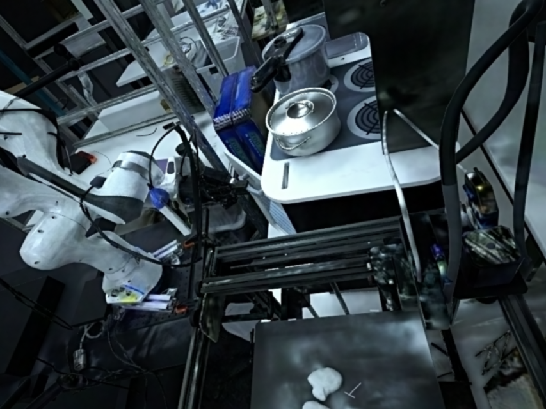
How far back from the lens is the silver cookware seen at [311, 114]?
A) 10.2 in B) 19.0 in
B
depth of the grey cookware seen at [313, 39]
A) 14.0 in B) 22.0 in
B
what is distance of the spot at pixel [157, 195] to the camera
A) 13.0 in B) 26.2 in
B
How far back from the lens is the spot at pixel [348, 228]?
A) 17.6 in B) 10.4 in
A
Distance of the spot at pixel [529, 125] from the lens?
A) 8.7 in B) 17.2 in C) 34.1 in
A
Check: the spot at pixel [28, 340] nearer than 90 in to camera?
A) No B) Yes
B
